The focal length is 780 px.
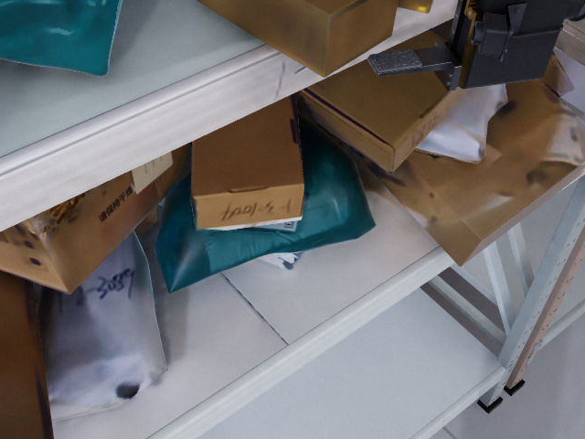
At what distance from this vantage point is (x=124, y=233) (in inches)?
36.22

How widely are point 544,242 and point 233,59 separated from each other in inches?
66.87

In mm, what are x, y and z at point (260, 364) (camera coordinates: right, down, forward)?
(-40, 180, 971)

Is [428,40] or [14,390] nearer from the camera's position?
[14,390]

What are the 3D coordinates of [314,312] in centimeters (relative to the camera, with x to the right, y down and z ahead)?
(2.9, 12.2, 102.9)

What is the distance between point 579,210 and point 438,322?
0.572 meters

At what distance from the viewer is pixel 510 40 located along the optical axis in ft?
2.066

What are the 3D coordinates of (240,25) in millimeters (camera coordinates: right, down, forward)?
(-41, -155, 621)

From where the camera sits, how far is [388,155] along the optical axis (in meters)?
0.961

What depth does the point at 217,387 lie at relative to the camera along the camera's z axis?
94.5 cm

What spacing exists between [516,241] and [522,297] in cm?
27.9

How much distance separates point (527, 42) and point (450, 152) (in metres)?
0.385

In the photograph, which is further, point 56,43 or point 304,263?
point 304,263

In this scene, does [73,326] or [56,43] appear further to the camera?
[73,326]

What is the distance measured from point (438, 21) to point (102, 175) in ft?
1.165

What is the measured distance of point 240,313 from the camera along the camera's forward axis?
1021 mm

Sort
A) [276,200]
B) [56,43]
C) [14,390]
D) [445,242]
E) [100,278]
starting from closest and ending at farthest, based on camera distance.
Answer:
1. [56,43]
2. [14,390]
3. [276,200]
4. [100,278]
5. [445,242]

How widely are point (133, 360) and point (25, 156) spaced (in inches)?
18.57

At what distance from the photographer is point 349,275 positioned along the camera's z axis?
1074 mm

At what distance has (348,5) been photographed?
555 millimetres

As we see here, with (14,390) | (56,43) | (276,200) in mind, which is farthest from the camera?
(276,200)

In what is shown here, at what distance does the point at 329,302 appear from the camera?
1041 millimetres

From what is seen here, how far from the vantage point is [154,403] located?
92.5 cm
